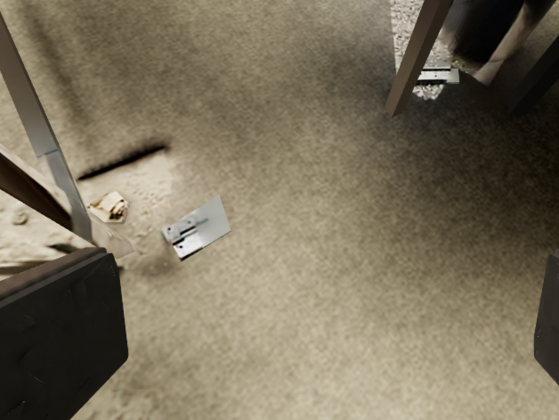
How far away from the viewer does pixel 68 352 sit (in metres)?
0.068

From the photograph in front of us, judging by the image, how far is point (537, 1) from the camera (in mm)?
707

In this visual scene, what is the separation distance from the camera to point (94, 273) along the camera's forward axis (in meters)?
0.076

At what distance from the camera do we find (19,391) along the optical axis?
59 mm

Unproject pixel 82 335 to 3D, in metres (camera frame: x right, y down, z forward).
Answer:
(-0.033, 0.023, 0.072)

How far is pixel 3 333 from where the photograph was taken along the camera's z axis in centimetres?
5.7

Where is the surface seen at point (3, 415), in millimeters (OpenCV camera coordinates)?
(-36, 28, 57)

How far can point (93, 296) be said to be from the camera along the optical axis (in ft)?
0.249

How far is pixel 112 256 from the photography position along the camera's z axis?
0.270ft

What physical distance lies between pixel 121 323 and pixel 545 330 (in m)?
0.087

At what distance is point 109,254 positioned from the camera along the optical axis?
0.081m
